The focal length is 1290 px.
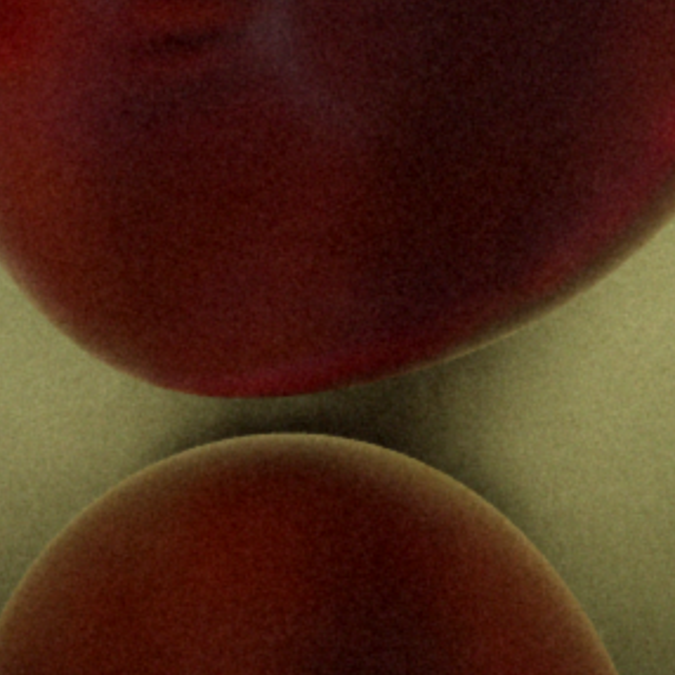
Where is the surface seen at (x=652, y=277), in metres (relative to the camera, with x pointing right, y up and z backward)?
(0.035, 0.007, -0.144)

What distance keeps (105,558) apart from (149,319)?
2.5 cm

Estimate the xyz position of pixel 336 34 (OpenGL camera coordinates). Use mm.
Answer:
(0, 19, -81)

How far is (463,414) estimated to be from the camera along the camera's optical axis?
0.481 feet

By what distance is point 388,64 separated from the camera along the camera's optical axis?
0.268 ft

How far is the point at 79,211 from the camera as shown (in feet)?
0.29

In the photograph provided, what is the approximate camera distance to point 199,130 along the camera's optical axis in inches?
3.29

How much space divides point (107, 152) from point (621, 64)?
3.4cm

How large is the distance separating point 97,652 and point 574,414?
0.222 ft

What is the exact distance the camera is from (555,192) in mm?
86

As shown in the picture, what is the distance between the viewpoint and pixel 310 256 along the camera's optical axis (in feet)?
0.28

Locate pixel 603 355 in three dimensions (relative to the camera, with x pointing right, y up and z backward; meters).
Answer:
(0.030, -0.002, -0.146)

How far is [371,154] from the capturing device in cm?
8.3

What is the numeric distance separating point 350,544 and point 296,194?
0.102 feet

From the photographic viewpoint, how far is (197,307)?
9.0cm

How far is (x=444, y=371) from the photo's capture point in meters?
0.15
